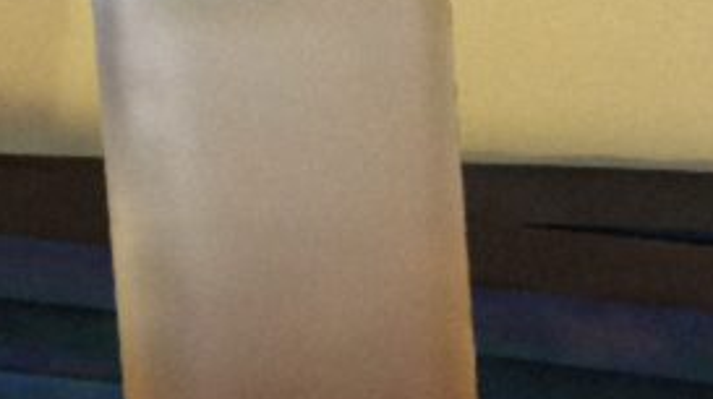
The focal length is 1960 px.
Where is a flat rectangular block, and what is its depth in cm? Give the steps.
Location: (335, 45)
Endpoints: (122, 384), (475, 359)
Span in the image = sqrt((475 - 122)^2 + (384 - 359)^2) = 354 px
True span: about 2.4 cm
Depth = focal length * true span / span in the image = 1960 * 2.4 / 354 = 13.3 cm
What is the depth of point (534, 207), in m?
0.319
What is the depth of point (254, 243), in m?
0.130
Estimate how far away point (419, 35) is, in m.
0.123
